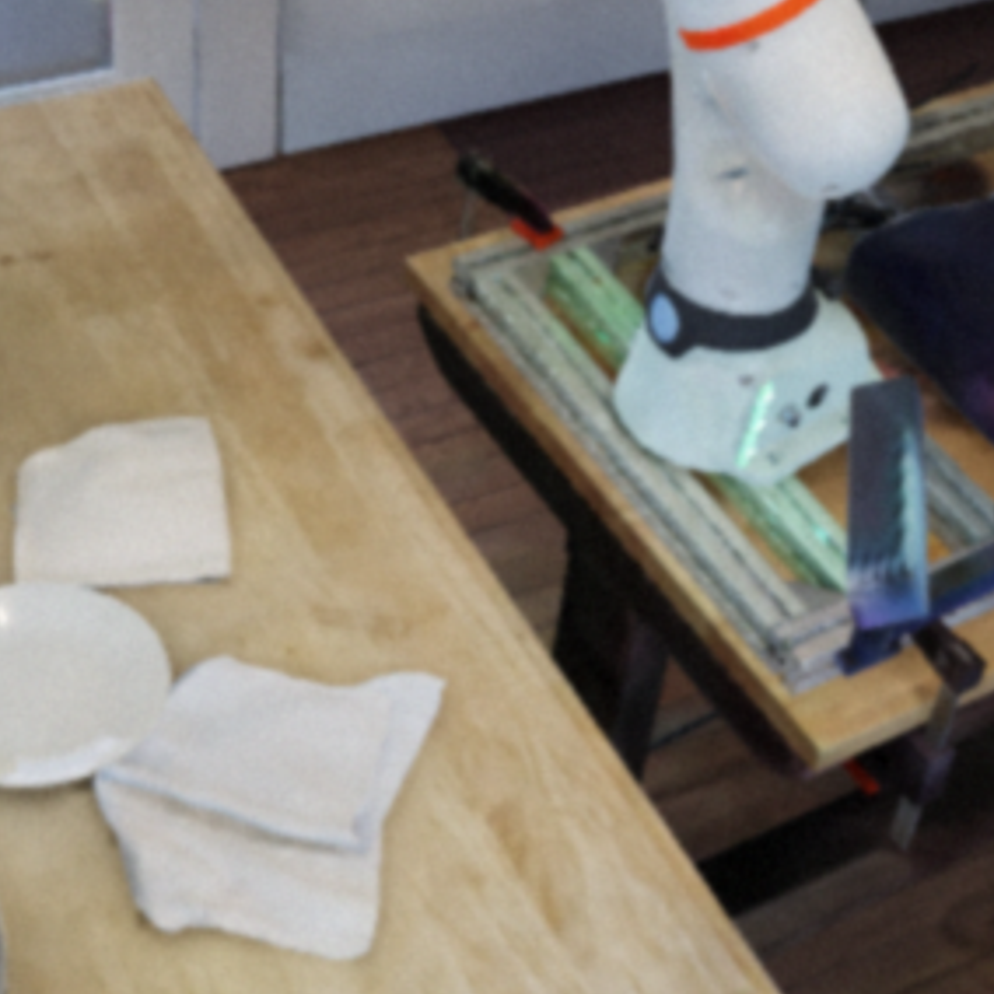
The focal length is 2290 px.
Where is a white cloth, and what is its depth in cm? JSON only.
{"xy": [243, 757], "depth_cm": 146.0}
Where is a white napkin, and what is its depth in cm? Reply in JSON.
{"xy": [148, 526], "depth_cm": 159.7}
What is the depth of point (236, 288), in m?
1.799
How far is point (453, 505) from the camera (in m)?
2.942
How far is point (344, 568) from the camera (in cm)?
160.5
